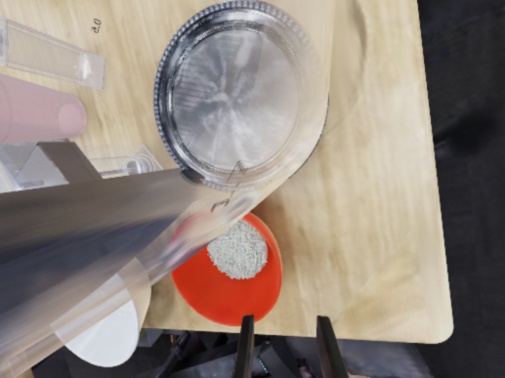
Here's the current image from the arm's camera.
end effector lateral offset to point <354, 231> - 7.4 centimetres to the right.
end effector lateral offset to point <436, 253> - 14.3 centimetres to the right.
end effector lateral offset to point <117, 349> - 19.8 centimetres to the left.
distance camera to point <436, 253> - 17.4 centimetres.
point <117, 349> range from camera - 23.4 centimetres.
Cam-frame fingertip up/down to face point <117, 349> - Down.
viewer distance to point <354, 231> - 18.8 centimetres.
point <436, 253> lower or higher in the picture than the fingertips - Higher.
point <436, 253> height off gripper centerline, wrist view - 0.8 centimetres up.
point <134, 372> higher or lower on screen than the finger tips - Lower.
